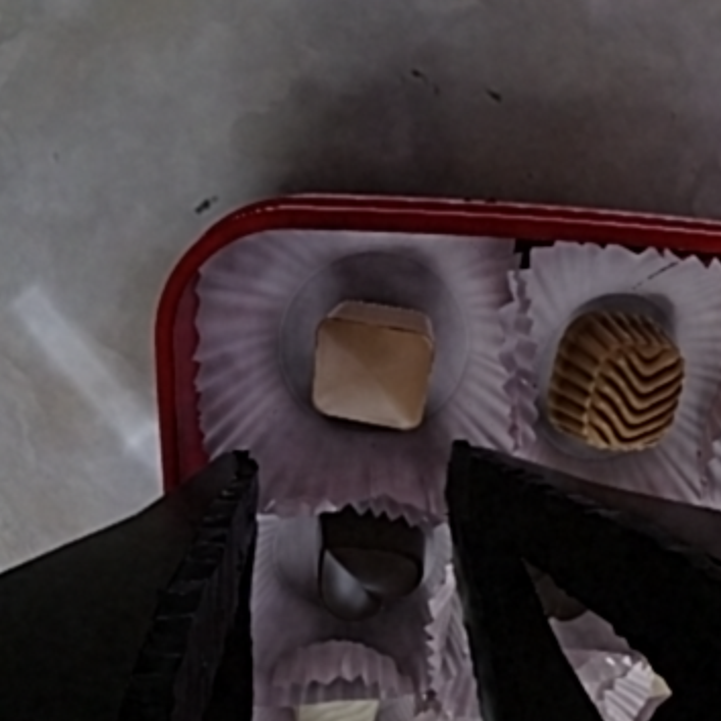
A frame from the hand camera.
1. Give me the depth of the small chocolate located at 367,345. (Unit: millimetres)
110 millimetres
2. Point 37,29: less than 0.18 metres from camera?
yes
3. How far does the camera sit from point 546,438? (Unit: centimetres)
13.6 centimetres
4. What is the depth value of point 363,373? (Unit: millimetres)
114 millimetres
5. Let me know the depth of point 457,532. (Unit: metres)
0.085 metres
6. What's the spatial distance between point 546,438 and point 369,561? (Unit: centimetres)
5.2 centimetres
